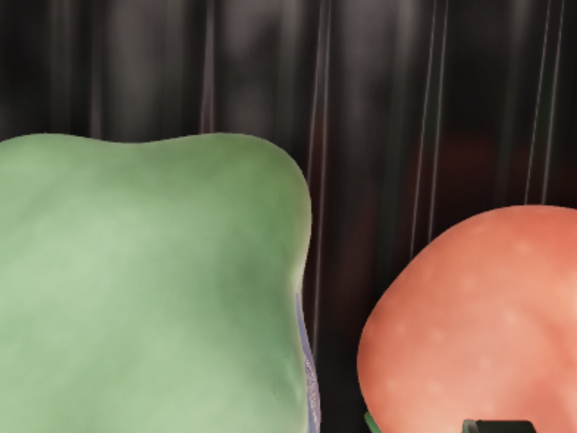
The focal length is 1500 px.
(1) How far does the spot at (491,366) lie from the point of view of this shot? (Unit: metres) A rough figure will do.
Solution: 0.22 m
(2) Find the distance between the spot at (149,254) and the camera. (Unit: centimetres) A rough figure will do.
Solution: 18 cm
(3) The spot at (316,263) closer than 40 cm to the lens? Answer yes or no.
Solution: Yes
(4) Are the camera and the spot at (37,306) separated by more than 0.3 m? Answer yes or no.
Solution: No
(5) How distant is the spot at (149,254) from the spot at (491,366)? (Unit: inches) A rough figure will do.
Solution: 2 in
